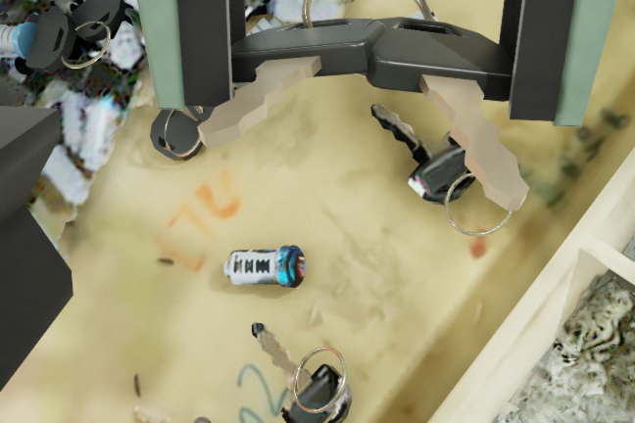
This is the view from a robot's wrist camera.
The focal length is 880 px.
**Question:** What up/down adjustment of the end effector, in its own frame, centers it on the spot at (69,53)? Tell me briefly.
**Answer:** The gripper should go 36 mm down.

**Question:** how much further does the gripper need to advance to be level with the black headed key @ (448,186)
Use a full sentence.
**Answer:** Projected onto the approach axis, the distance from the fingertips to the black headed key @ (448,186) comes to 212 mm.

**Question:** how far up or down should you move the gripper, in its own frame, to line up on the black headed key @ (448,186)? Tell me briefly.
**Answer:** Go 72 mm down.

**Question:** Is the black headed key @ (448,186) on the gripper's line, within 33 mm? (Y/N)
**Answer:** N

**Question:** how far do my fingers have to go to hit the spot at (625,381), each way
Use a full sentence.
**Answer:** Your fingertips get to the spot at (625,381) if you move the hand 78 mm right, 113 mm down and 145 mm forward.

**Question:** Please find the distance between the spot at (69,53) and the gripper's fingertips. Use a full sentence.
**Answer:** The separation between the fingertips and the spot at (69,53) measures 317 mm.

